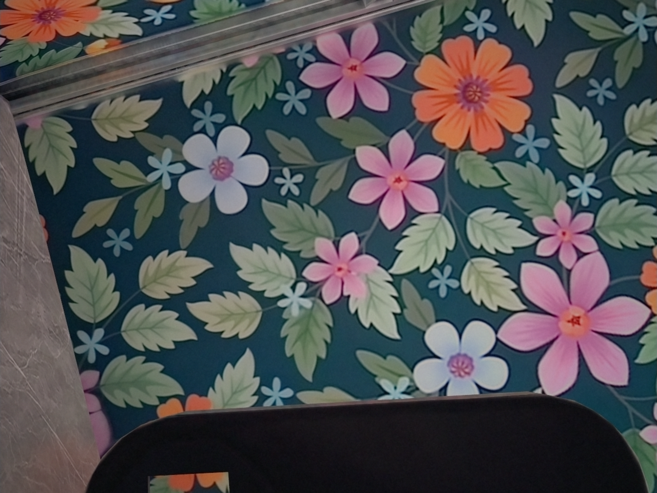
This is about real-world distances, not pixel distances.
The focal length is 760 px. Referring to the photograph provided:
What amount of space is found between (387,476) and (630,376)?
0.693 meters

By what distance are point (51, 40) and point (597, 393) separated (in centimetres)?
60.6

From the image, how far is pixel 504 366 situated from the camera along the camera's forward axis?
2.393ft

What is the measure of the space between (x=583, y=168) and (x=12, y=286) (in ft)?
1.756

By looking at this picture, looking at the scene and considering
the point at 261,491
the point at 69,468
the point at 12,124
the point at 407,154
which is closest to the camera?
the point at 261,491

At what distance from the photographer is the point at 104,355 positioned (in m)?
0.730

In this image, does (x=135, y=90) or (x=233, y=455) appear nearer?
(x=233, y=455)

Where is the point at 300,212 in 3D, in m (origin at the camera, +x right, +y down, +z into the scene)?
(-0.028, -0.033, 0.747)

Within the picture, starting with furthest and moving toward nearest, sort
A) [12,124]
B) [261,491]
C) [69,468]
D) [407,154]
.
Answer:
1. [407,154]
2. [12,124]
3. [69,468]
4. [261,491]

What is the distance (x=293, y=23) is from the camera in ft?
2.438

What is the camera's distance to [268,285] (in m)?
0.739

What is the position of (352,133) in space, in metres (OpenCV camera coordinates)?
(0.024, -0.113, 0.758)

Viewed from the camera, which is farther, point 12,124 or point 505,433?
point 12,124

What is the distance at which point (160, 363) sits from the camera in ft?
2.394

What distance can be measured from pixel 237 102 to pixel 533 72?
30.1cm

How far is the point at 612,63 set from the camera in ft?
2.517

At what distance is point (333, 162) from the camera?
0.754 metres

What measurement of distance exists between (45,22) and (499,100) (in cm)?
43.3

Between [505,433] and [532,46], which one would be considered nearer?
[505,433]

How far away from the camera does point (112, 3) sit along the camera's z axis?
2.160 feet

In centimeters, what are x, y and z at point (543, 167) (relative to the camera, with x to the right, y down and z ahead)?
(21.4, -7.8, 75.2)

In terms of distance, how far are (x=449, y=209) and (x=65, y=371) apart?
0.385m

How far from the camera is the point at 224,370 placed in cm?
73.0
